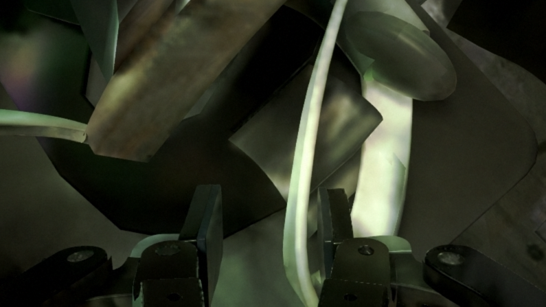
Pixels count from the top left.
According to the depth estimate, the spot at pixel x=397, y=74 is 23 centimetres from the camera.
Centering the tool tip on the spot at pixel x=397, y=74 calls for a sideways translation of 4 centimetres to the right.
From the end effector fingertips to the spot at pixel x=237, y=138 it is 5 centimetres.
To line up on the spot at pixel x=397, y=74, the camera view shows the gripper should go up.
